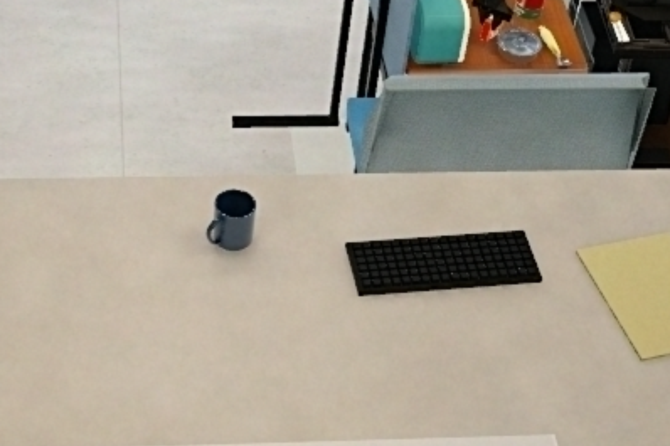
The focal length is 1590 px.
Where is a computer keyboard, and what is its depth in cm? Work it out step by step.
Location: (430, 271)
Edges: (352, 269), (533, 255)
Size in pixels = √((533 - 352)² + (269 - 255)²) = 182 px
Real size ≈ 35.5 cm
Depth = focal length × real size / size in pixels = 1590 × 35.5 / 182 = 310.1 cm
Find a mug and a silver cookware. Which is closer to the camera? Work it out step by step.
Mug: pixel (231, 212), depth ≈ 309.0 cm
Silver cookware: pixel (517, 46), depth ≈ 357.7 cm
Comparison: 309.0 < 357.7
Answer: mug
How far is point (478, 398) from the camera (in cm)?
283.1
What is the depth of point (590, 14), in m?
4.087
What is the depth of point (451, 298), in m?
3.003
